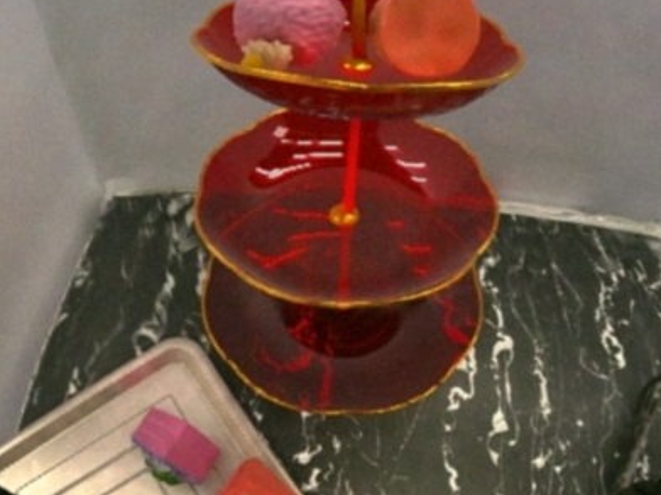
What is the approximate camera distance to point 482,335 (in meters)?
0.355

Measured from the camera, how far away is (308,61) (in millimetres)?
193

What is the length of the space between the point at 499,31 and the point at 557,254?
12.03 inches

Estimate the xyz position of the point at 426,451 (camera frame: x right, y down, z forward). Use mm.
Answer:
(75, 154, 286)

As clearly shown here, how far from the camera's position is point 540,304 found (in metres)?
0.378

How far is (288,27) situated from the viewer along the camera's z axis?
172mm

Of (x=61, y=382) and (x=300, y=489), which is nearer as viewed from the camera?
(x=300, y=489)

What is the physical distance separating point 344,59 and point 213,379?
0.248 m

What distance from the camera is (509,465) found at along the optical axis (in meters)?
0.276

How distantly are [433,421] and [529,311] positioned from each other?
154 millimetres

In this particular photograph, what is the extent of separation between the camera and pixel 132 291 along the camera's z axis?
379 millimetres

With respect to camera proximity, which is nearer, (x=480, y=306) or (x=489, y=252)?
(x=480, y=306)

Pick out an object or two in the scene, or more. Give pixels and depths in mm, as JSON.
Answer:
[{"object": "salmon pink round cake", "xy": [416, 32], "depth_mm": 186}, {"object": "pink purple cake slice", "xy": [180, 451], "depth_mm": 241}]

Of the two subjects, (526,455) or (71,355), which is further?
(71,355)

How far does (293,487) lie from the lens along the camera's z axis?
0.256m

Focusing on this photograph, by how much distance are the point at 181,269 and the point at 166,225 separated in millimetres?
70

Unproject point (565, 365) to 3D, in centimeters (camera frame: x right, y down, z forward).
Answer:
(21.9, 10.3, 33.4)

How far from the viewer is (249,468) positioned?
0.240m
